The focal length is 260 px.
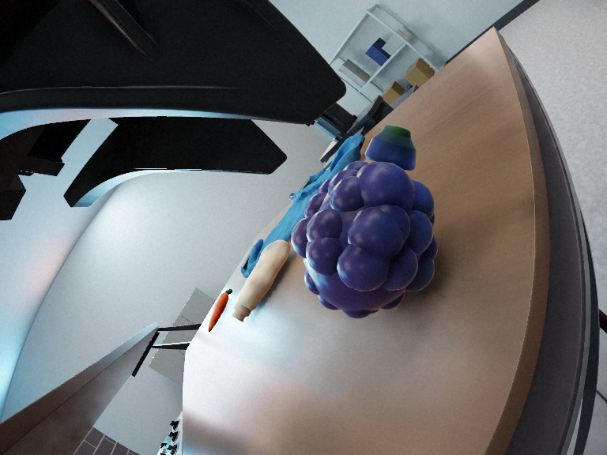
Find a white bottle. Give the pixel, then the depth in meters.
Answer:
(261, 286), 0.254 meters

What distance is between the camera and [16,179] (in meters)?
0.088

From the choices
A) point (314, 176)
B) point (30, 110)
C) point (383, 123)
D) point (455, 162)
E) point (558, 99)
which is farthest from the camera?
point (558, 99)

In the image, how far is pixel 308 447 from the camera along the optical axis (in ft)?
0.245

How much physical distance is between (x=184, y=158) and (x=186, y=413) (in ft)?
0.991

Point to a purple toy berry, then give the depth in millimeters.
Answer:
(359,246), 65 millimeters

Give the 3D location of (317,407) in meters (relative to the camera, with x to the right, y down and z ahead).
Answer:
(0.006, 0.073, 0.089)

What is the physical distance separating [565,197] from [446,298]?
60 mm

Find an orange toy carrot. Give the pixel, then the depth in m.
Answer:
(224, 298), 0.473 m

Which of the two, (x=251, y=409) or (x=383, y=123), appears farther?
(x=383, y=123)

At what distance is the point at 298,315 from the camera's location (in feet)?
0.549

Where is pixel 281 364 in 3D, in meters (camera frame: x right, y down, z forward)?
(-0.013, 0.081, 0.140)

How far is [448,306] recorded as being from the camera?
7.1cm

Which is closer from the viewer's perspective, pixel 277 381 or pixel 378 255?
pixel 378 255

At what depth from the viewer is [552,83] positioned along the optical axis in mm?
835

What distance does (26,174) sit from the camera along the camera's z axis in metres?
0.076

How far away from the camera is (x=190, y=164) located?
0.369 feet

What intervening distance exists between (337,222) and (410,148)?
0.032 m

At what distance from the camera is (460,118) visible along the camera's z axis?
131mm

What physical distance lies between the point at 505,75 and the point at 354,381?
0.583 ft
